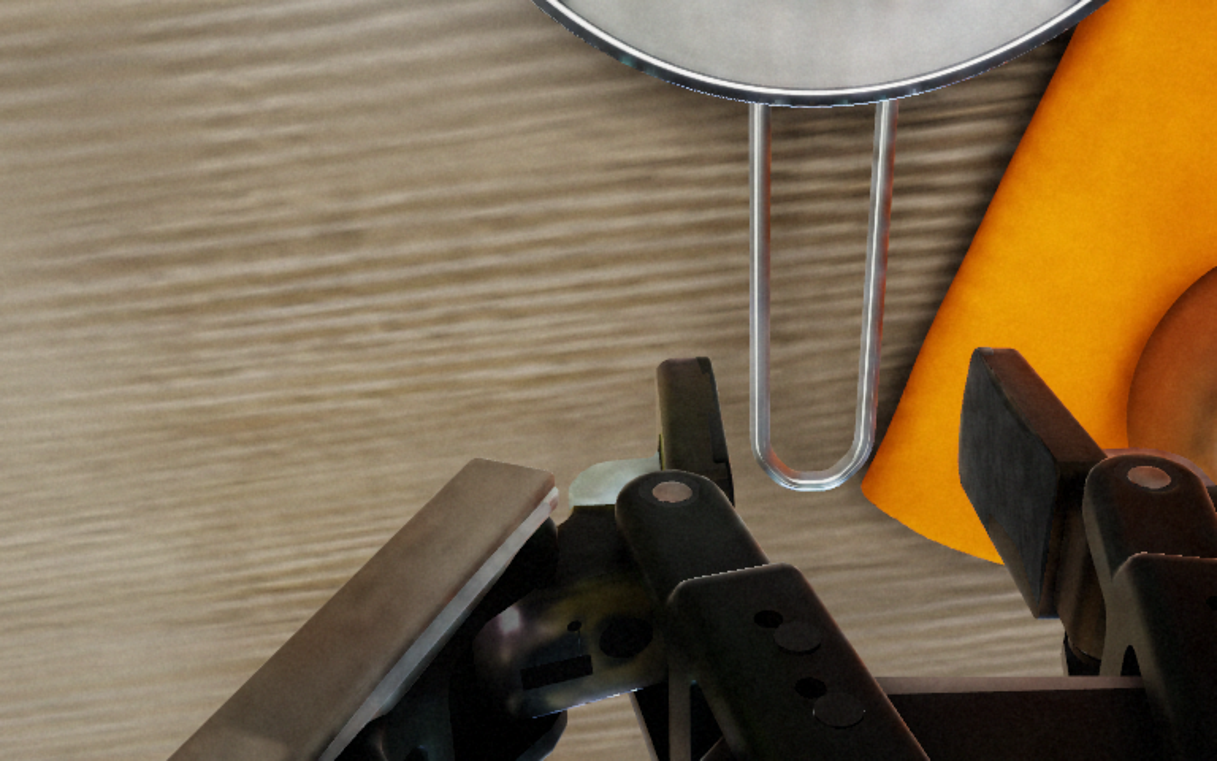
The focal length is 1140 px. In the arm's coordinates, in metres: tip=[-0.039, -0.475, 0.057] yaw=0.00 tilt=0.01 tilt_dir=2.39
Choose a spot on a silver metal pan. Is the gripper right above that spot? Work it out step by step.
Silver metal pan: at (981, 38)
Spot straight below the gripper: (791, 300)
Offset right in the image ≈ 0.025 m
Offset up in the image ≈ 0.050 m
Image right, in the arm's axes = (cos(yaw), sin(yaw)) = (cos(0.00), sin(0.00)) = (1.000, 0.000)
Image up, in the arm's axes = (-sin(yaw), cos(yaw)) = (0.000, 1.000)
Move = offset right × image right + offset up × image up = 0.025 × (1.000, 0.000) + 0.050 × (0.000, 1.000) = (0.025, 0.050) m
Target = tip + move = (-0.039, -0.475) + (0.025, 0.050) = (-0.014, -0.425) m
Distance to move = √(0.025² + 0.050²) = 0.056 m
Lined up (within 0.02 m)? 0.056 ≥ 0.02, so no
